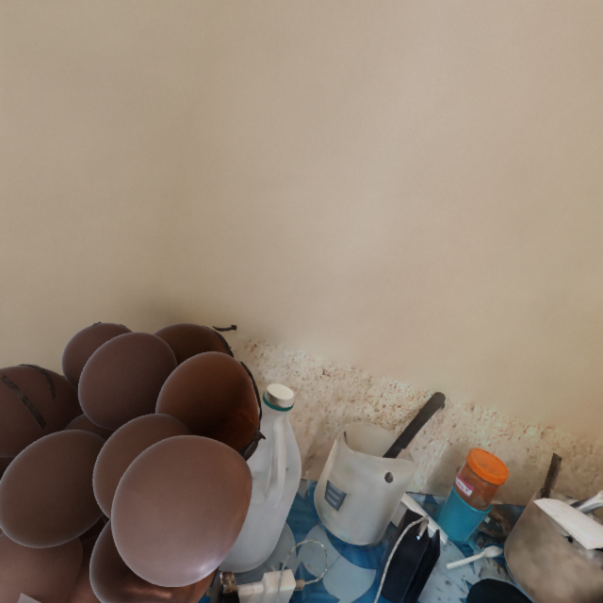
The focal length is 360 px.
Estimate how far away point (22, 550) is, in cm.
34.0
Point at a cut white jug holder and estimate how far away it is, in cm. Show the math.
Position in the image: (366, 486)
Edges: (334, 535), (388, 431)
Size in the image = sqrt((388 - 334)^2 + (535 - 431)^2) = 117 px
True size: about 20.4 cm
Depth = focal length * true size / size in the image = 360 * 20.4 / 117 = 62.8 cm
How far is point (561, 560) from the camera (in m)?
0.59
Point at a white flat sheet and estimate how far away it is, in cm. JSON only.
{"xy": [570, 518], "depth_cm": 60.4}
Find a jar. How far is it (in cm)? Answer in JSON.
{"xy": [465, 488], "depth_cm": 68.4}
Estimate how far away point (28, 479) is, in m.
0.31
